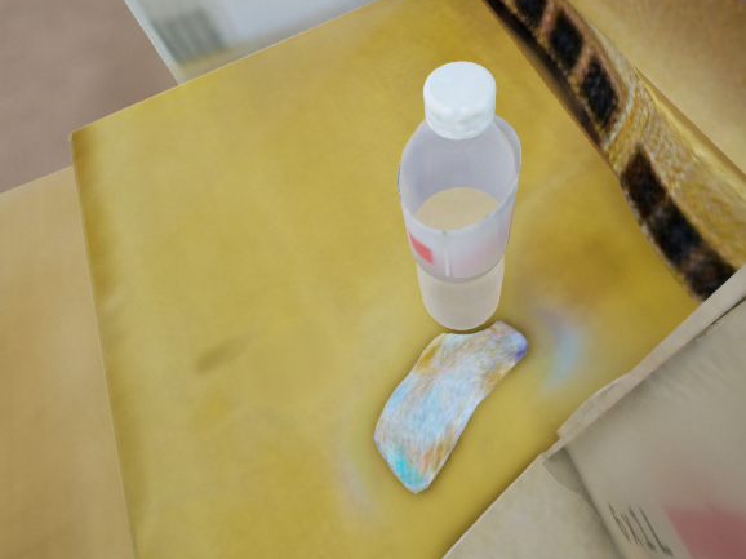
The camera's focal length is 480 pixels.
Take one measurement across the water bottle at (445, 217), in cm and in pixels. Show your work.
True size ≈ 6.3 cm
Edges: (402, 210), (510, 228)
Size in the image = √((510 − 402)² + (228 − 210)²) = 109 px
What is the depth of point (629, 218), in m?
0.42
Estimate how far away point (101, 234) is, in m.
0.47
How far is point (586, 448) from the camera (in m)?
0.27
